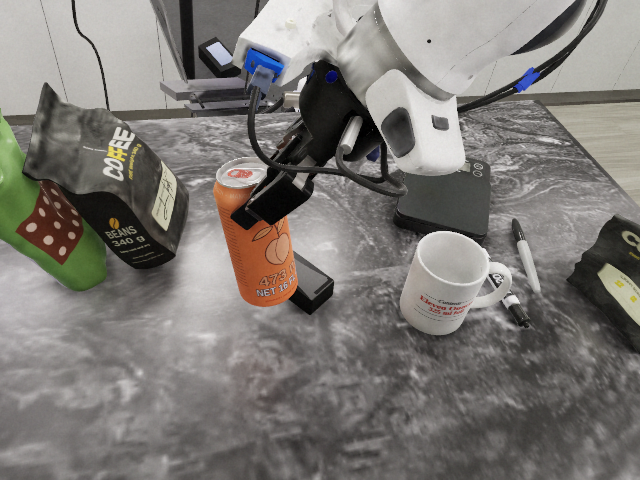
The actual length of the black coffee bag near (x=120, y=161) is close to 204 mm.
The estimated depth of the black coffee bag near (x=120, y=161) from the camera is 584 mm.
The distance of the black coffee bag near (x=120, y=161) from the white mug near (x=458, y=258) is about 403 mm.
